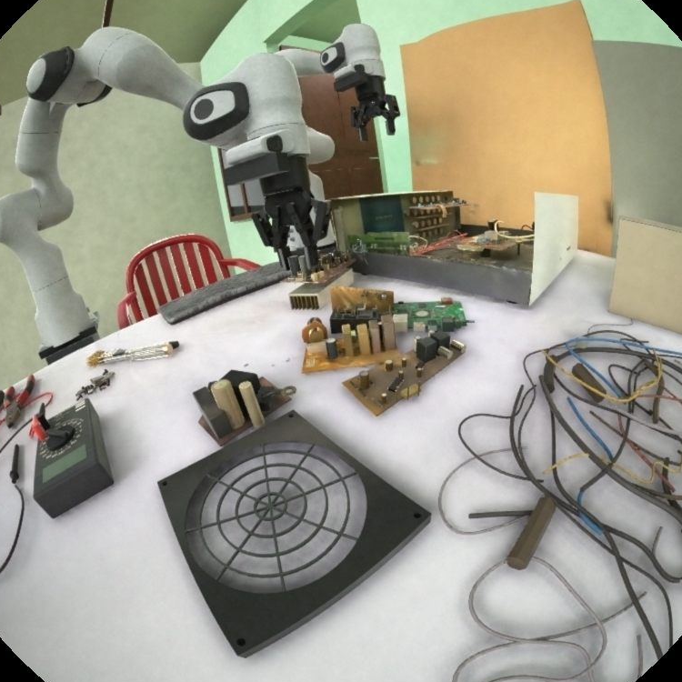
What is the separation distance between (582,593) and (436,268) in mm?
439

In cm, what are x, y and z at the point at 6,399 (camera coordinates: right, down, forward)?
(-57.3, 10.3, 30.7)

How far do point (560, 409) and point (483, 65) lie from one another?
3.321 ft

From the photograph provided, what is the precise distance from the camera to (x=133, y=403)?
0.299 metres

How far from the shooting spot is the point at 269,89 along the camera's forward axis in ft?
1.038

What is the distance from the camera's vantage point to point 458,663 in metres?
0.076

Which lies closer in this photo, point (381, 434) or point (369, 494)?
point (369, 494)

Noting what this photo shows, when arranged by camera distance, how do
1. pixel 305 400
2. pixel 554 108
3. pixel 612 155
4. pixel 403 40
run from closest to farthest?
1. pixel 305 400
2. pixel 612 155
3. pixel 554 108
4. pixel 403 40

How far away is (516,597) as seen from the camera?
9.8 cm

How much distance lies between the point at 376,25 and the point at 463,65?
0.674m

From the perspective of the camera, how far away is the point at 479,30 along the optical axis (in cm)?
54.5

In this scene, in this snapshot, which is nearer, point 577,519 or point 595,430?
point 577,519

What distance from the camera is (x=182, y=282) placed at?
113.5 cm

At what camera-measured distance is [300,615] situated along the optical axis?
0.103 metres

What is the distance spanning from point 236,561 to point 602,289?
24.38 inches

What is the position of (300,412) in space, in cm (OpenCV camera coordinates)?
(-3.4, 6.1, 26.0)

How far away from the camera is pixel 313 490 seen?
0.173 meters

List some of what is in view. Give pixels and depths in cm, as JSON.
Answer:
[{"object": "dark grey multimeter", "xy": [83, 460], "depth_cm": 17.6}, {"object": "black fan grille", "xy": [390, 523], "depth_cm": 14.6}, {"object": "clear screwdriver voltage tester", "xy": [148, 351], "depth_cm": 38.9}, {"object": "red plastic chair", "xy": [205, 246], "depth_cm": 114.7}, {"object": "brown circuit board", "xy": [327, 265], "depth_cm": 50.0}]
